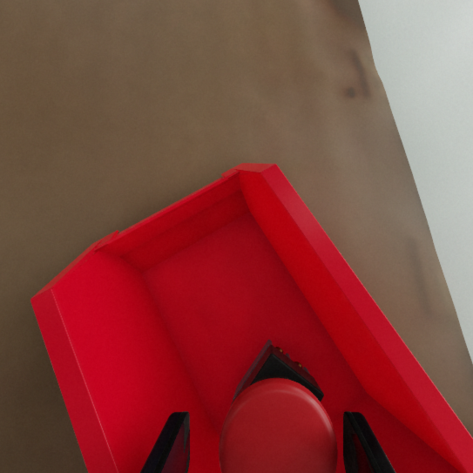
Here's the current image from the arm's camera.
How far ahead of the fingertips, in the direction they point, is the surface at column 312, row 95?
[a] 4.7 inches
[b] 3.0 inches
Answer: [a]
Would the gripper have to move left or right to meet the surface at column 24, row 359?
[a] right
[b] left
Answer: [b]
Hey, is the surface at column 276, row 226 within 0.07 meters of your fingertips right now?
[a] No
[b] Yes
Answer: [a]
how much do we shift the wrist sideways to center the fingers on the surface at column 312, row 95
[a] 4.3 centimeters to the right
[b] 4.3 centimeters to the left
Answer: [a]
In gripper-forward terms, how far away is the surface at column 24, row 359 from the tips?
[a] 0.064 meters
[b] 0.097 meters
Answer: [a]
